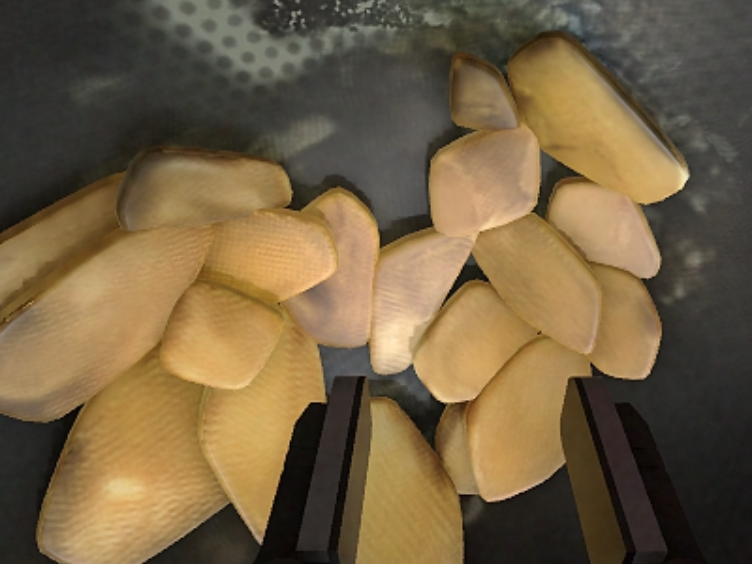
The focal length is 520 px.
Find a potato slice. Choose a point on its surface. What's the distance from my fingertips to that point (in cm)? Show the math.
Where the fingertips would meet: at (468, 418), depth ≈ 11.6 cm
Potato slice: at (501, 164), depth ≈ 17.2 cm
Forward = object depth - fingertip depth = 17.2 - 11.6 = 5.6 cm
Right of the fingertips ≈ 1.4 cm
Down from the fingertips ≈ -6.2 cm
Distance = √(forward² + right² + down²) = √(5.6² + 1.4² + (-6.2)²) = 8.5 cm
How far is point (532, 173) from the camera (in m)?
0.173
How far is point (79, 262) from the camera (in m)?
0.136
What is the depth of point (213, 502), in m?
0.180
